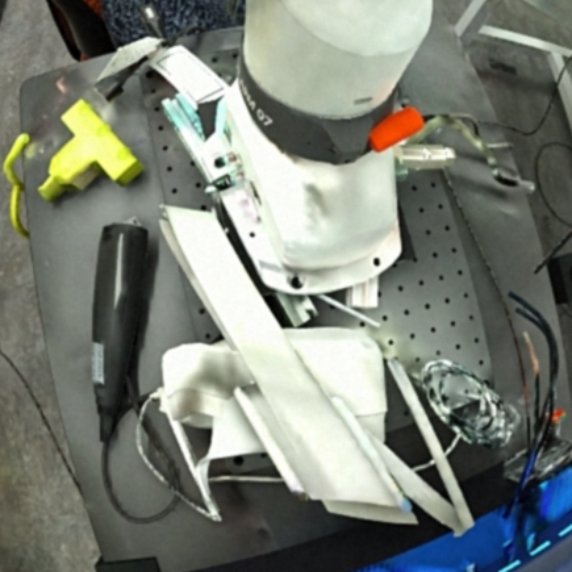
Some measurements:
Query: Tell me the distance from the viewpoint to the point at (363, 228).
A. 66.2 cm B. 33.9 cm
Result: B
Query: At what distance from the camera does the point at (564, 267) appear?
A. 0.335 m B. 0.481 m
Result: B
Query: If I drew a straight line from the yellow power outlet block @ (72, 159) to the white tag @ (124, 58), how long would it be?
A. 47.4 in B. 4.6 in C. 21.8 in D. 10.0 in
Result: B
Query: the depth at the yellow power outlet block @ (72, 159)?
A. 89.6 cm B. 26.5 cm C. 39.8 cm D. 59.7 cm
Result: C
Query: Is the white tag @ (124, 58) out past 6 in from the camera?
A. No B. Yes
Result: B
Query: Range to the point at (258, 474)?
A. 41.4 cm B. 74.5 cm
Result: A
